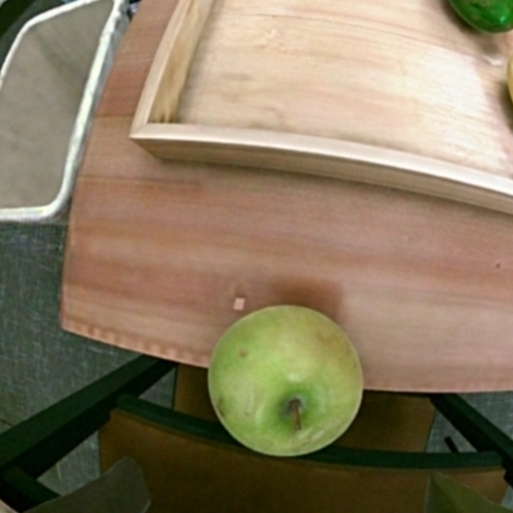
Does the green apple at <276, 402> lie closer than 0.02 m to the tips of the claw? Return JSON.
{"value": false}
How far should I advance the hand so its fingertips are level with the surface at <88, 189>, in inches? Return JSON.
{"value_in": 3.8}
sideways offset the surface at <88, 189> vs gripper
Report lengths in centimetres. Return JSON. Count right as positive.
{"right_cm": -13.4}
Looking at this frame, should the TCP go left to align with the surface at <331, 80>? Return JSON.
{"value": false}
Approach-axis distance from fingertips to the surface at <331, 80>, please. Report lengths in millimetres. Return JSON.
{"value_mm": 93}
